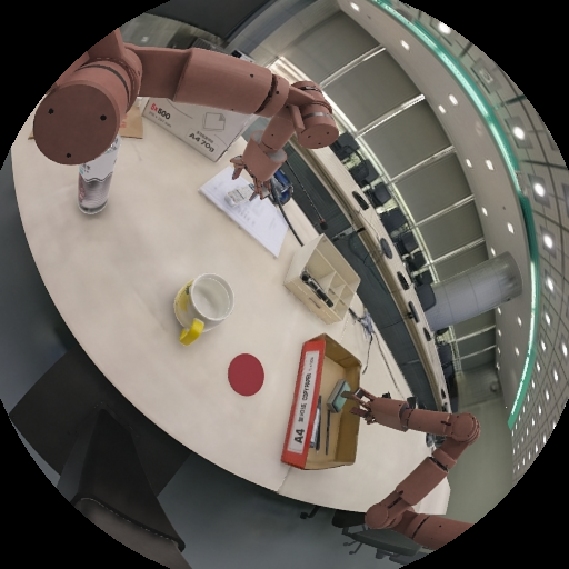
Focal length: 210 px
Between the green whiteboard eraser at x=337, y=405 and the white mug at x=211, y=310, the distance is 42.4 centimeters.
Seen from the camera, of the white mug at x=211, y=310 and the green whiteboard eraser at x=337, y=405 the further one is the green whiteboard eraser.
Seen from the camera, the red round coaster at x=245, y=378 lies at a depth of 39.5 centimeters.
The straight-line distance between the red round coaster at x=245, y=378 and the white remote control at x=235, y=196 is 46.4 centimeters.
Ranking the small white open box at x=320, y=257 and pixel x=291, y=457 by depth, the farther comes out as the small white open box at x=320, y=257.
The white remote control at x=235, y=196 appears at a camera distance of 54.2 centimeters.
